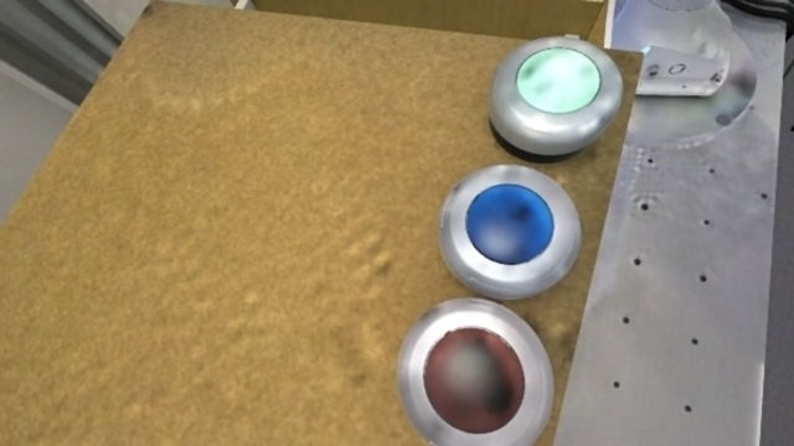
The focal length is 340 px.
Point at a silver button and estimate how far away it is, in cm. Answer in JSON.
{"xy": [474, 274], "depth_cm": 17.1}
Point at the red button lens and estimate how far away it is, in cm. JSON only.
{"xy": [458, 372], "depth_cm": 15.5}
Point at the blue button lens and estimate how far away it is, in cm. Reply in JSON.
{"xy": [503, 233], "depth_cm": 17.1}
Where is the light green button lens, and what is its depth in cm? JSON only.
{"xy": [545, 89], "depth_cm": 19.1}
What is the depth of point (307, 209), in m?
0.238
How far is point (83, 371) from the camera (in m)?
0.228
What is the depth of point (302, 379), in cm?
20.4
